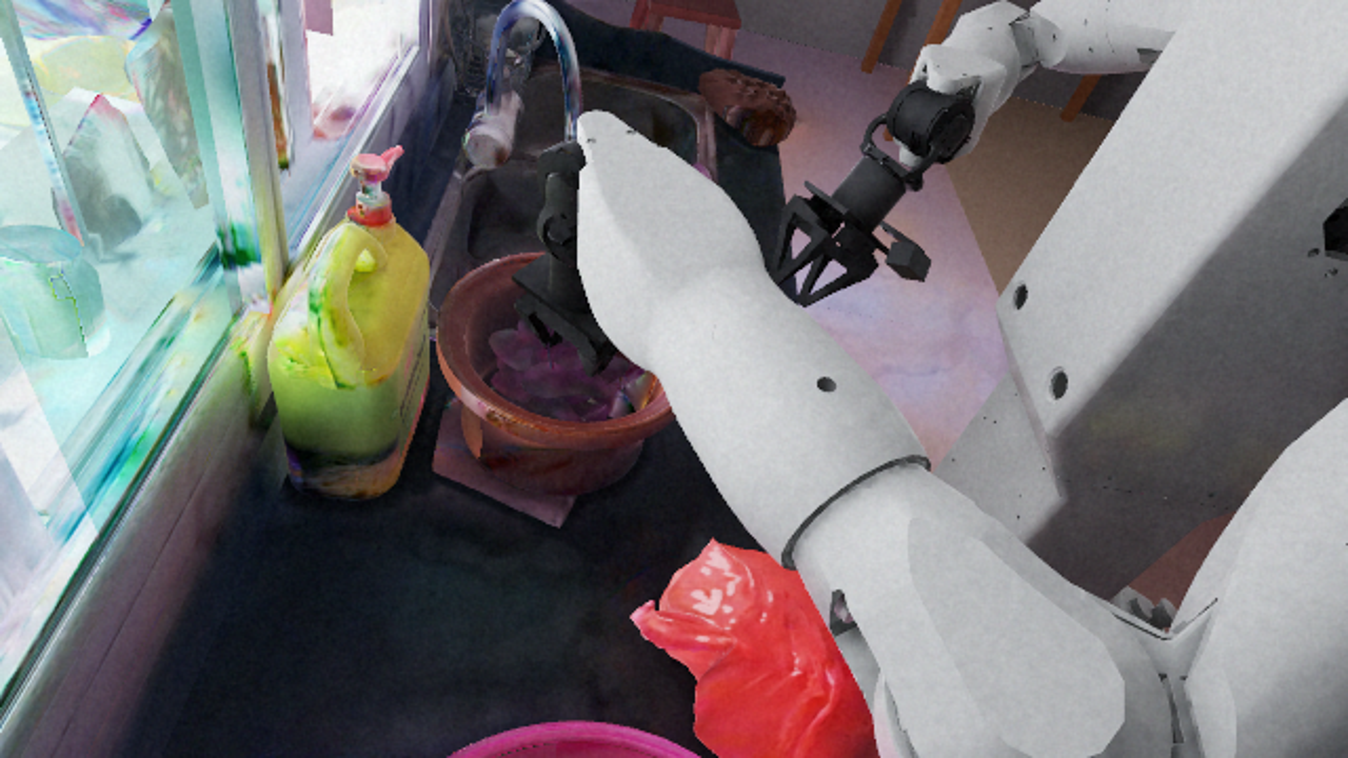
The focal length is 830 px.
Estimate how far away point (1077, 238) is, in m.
0.722
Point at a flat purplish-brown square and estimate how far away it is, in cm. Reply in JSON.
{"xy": [445, 460], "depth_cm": 85.6}
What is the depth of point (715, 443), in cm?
43.9
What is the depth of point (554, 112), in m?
1.563
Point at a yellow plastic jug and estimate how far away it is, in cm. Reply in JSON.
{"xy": [333, 407], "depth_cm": 69.7}
